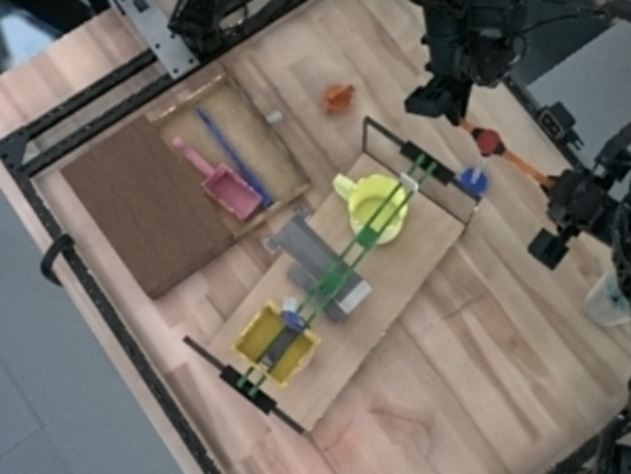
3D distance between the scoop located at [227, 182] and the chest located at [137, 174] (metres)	0.14
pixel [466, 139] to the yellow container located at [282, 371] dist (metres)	0.53
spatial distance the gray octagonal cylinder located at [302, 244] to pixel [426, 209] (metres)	0.24
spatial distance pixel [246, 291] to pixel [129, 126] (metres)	0.32
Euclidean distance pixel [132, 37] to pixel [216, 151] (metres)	0.25
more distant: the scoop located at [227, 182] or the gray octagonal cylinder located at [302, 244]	scoop
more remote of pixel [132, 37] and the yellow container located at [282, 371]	pixel [132, 37]
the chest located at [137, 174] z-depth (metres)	1.37
